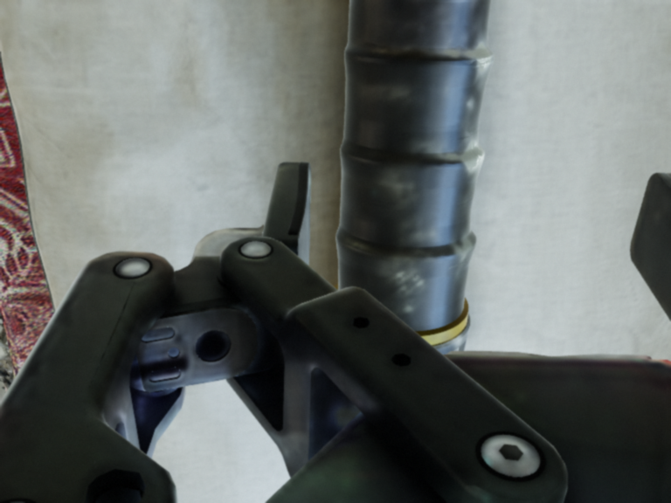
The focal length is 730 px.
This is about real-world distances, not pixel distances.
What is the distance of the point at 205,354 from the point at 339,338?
0.035m

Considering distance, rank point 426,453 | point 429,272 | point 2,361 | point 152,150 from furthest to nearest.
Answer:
point 2,361 > point 152,150 > point 429,272 > point 426,453

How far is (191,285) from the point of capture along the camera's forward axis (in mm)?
118

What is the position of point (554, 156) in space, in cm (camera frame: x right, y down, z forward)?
(7.6, -3.3, 25.4)

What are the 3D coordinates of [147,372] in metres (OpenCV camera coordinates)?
(-0.030, 0.019, 0.116)

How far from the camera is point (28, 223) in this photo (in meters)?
0.362

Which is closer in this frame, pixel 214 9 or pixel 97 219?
pixel 214 9

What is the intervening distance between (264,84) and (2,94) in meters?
0.155

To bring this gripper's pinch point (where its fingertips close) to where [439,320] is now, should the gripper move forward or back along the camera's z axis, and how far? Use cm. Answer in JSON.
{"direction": "forward", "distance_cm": 6.8}

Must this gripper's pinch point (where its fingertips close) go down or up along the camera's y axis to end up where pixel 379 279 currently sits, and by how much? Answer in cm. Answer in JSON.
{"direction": "down", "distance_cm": 2.4}

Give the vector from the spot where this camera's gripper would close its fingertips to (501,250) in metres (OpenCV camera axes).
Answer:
(0.030, 0.015, 0.096)

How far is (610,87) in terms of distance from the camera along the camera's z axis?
0.815ft

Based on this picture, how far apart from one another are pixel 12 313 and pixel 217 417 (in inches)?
6.51

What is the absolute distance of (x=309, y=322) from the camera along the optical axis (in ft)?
0.311

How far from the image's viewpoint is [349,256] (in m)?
0.235

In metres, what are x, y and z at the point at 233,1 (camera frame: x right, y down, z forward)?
(-0.033, -0.080, 0.233)

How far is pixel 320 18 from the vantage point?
23.6cm

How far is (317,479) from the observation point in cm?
8.1

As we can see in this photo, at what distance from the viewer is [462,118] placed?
0.697 ft

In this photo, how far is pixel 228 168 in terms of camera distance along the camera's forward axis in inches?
10.02

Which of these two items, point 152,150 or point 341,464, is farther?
point 152,150

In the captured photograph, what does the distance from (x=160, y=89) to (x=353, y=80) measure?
0.074 metres

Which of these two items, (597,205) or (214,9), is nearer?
(214,9)

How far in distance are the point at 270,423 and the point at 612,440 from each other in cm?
5.2

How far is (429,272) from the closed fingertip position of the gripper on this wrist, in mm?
61

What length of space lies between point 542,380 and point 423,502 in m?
0.027

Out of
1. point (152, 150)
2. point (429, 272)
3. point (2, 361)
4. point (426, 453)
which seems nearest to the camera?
point (426, 453)
